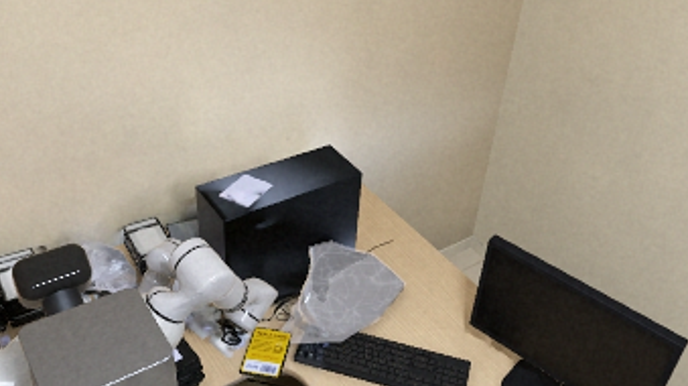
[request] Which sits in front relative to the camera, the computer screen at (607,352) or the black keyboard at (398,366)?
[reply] The computer screen.
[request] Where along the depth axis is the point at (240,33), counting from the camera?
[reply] 1.97 meters.
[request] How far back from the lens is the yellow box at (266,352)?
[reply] 1.80 meters.
